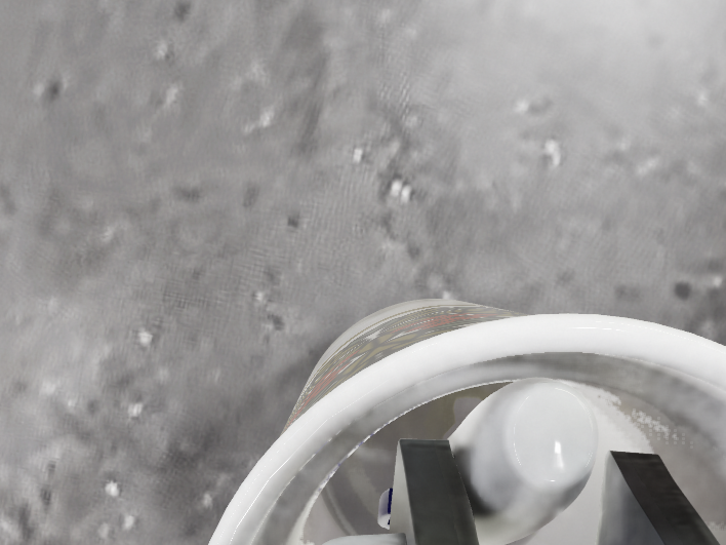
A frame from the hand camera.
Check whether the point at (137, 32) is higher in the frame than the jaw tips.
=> yes
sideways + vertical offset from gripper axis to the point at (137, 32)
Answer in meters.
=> 0.073m to the left / 0.061m up
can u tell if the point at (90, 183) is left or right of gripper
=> left
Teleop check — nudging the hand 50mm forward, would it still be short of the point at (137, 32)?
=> yes
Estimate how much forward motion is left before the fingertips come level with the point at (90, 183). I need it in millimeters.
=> about 118mm
